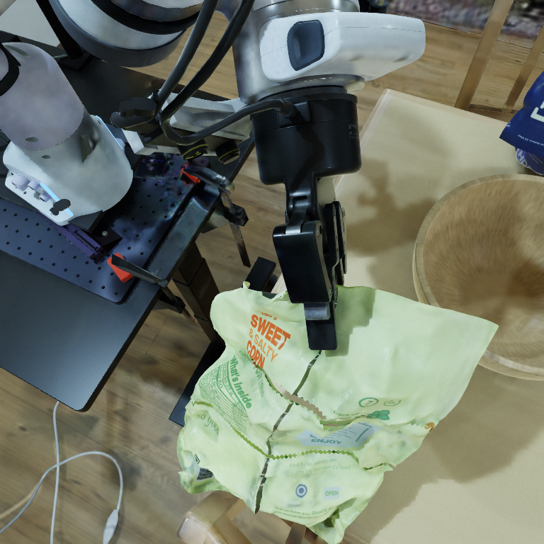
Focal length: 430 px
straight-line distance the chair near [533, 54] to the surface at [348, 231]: 67.7 cm
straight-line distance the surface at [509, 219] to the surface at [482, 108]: 61.9 cm
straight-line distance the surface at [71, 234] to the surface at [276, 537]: 101.2 cm
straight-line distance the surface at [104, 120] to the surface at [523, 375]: 82.9 cm
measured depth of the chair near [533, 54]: 96.8 cm
